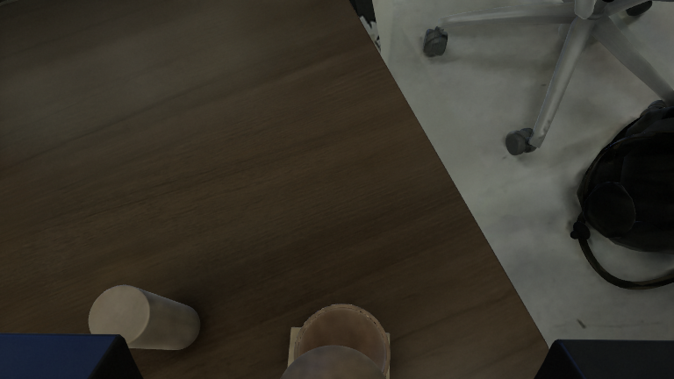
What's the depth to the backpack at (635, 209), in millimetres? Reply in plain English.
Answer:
Roughly 983 millimeters.
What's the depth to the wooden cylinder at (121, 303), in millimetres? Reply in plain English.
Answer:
Roughly 217 millimeters.
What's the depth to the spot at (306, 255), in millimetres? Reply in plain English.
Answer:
Roughly 318 millimeters.
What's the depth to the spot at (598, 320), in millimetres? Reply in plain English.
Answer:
Roughly 989 millimeters.
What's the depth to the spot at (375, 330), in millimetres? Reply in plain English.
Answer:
Roughly 229 millimeters.
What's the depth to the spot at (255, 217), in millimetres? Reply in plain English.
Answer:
Roughly 327 millimeters.
